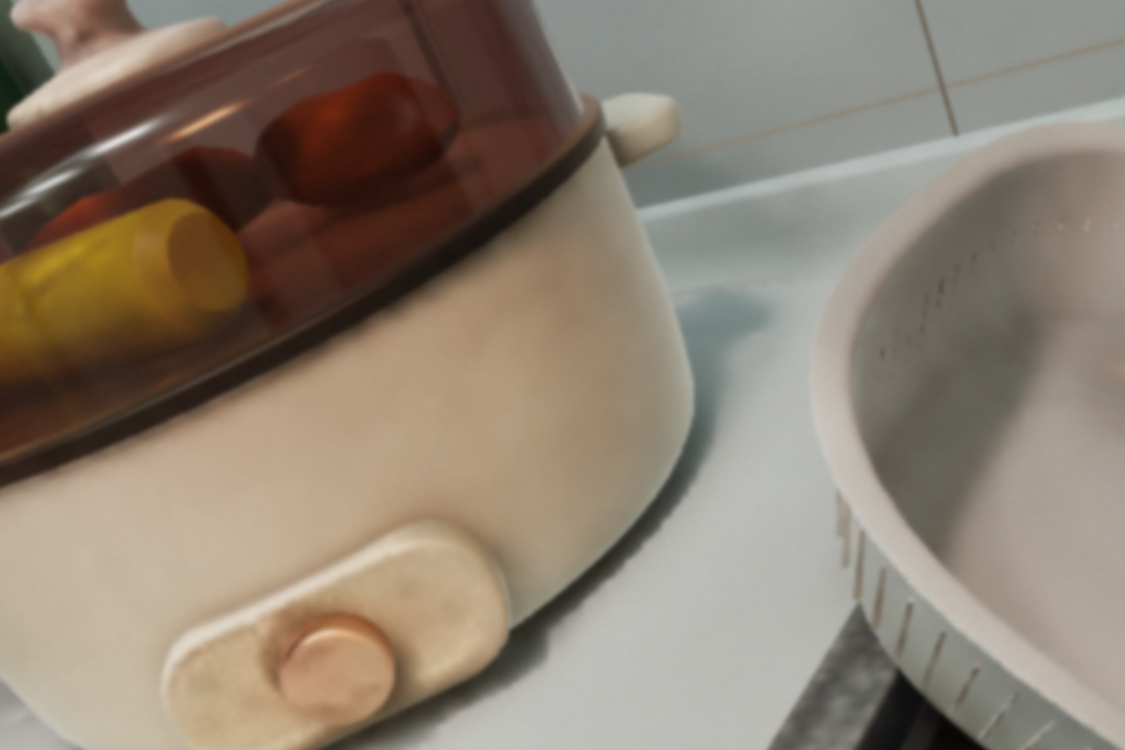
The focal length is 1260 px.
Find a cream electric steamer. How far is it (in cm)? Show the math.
Position in the image: (423, 467)
Endpoints: (243, 348), (421, 700)
Apparent span = sqrt((421 - 243)**2 + (700 - 348)**2) = 394 px
Actual span ~ 13.7 cm
Depth = focal length * actual span / apparent span = 1260 * 13.7 / 394 = 43.8 cm
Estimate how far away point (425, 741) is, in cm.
45.2
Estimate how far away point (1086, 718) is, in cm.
26.0
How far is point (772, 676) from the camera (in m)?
0.40
